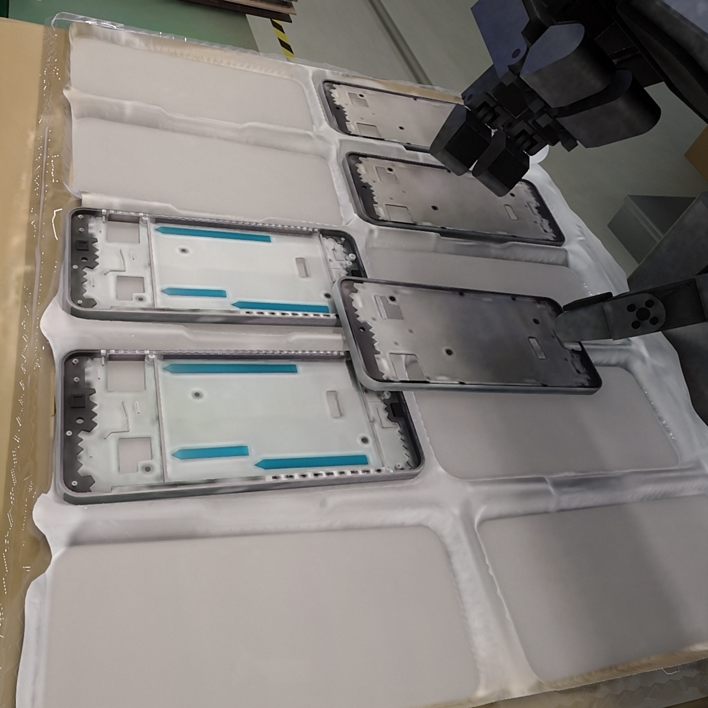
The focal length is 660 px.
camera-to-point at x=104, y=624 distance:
24.5 centimeters.
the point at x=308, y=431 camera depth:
32.6 centimeters.
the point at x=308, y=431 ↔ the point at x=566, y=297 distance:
23.9 centimeters.
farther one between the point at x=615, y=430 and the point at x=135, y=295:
The point at x=615, y=430.
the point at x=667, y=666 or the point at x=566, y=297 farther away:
The point at x=566, y=297.
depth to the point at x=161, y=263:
36.4 centimeters.
